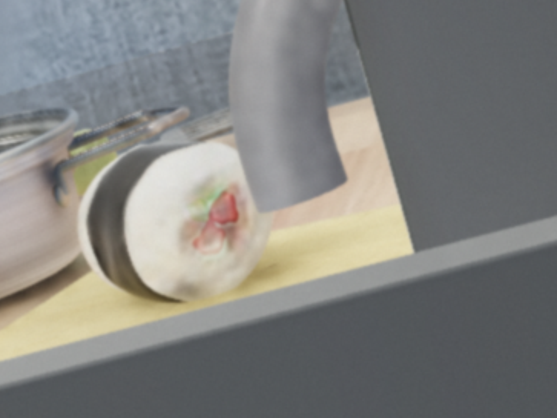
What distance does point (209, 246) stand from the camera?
975 millimetres

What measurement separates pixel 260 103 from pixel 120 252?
1.221 feet

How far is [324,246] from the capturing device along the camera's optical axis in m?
1.001

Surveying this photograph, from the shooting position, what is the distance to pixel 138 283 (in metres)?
0.979

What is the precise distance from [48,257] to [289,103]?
50.6cm

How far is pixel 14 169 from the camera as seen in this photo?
110.1 cm

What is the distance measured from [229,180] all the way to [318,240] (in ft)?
0.130

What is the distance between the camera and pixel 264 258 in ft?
3.302

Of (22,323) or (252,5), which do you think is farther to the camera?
(22,323)

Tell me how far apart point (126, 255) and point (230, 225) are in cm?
2.1

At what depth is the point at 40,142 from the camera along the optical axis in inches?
43.54

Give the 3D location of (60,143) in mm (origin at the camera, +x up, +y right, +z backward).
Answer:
(15, -49, -1118)

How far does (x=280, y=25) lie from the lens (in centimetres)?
60.7

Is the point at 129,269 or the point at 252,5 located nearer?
the point at 252,5

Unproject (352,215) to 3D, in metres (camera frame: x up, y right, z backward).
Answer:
(-0.001, 0.015, -1.032)

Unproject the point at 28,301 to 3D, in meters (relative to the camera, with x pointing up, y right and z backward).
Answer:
(-0.021, -0.056, -1.100)

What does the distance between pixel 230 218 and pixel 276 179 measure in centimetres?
36.6

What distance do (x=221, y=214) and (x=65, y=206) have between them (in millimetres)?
147

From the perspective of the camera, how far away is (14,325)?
3.327 feet

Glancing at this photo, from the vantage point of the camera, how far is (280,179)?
61.0 cm
